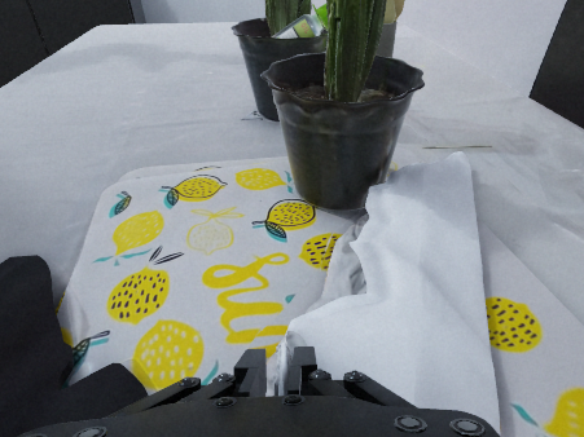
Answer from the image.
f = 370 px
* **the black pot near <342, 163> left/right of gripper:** right
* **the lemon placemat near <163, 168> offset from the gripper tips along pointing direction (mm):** 212
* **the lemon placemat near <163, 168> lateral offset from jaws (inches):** 5.2 left
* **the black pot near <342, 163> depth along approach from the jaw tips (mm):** 119
